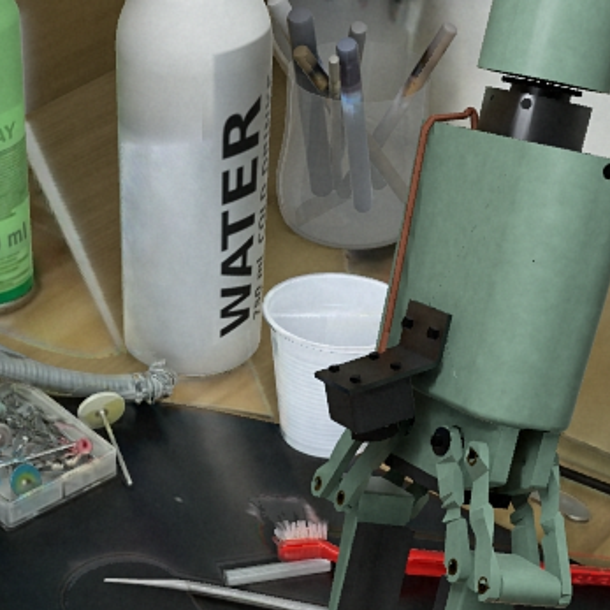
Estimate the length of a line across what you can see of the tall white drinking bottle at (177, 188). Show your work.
Physical size ≈ 7.7 cm
Endpoints: (119, 188), (267, 188)
Size in the image = 267 - 119 = 148 px
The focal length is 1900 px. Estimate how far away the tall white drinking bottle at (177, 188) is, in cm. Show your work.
Distance from the camera = focal length * physical size / size in the image = 1900 * 7.7 / 148 = 98.9 cm
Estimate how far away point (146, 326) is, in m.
1.032
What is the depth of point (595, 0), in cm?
62.9
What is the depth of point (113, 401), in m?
0.990
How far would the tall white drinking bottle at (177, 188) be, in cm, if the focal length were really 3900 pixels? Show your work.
Distance from the camera = focal length * physical size / size in the image = 3900 * 7.7 / 148 = 202.9 cm
